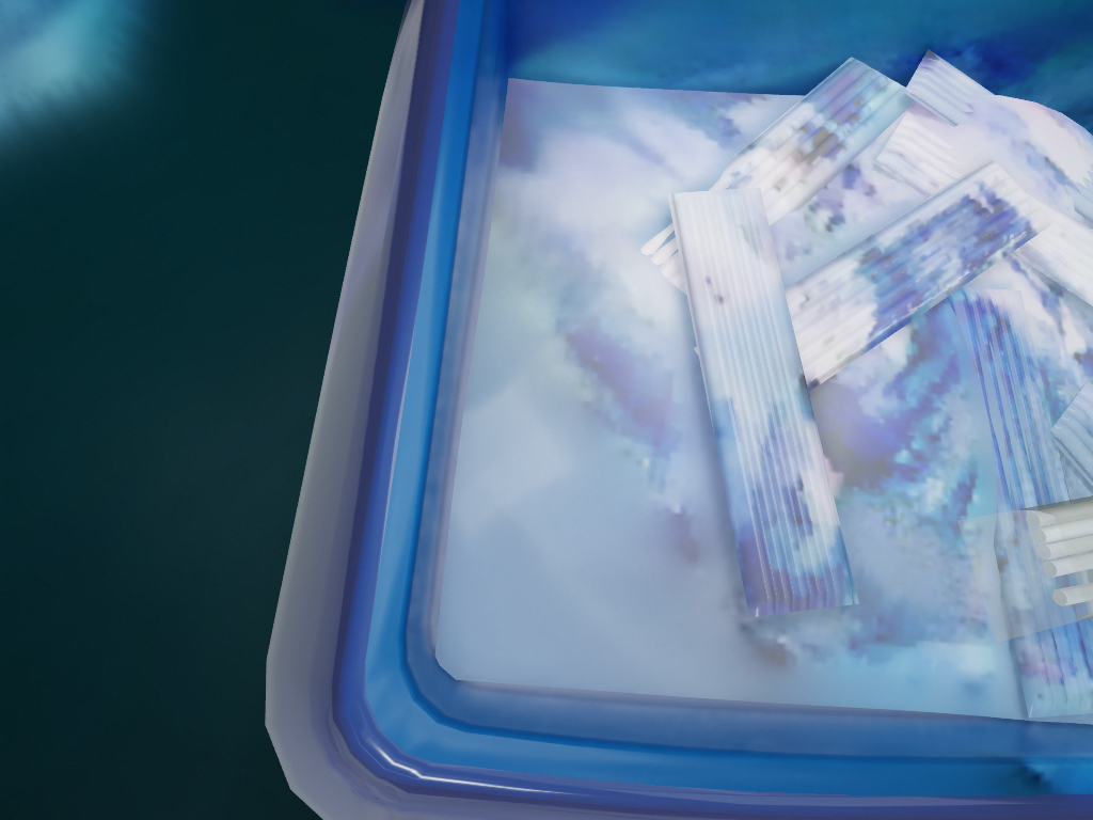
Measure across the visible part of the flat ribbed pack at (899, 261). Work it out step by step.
Real span ≈ 5.2 cm
Opposite edges: (877, 229), (931, 307)
Span in the image = √((931 - 877)² + (307 - 229)²) = 95 px
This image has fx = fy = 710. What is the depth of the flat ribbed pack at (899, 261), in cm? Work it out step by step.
Depth = focal length × real span / span in the image = 710 × 5.2 / 95 = 38.9 cm
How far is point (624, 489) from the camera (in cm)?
34.9
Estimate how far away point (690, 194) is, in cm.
38.5
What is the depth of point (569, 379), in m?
0.360
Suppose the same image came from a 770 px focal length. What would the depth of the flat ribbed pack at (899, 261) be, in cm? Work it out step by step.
Depth = focal length × real span / span in the image = 770 × 5.2 / 95 = 42.1 cm
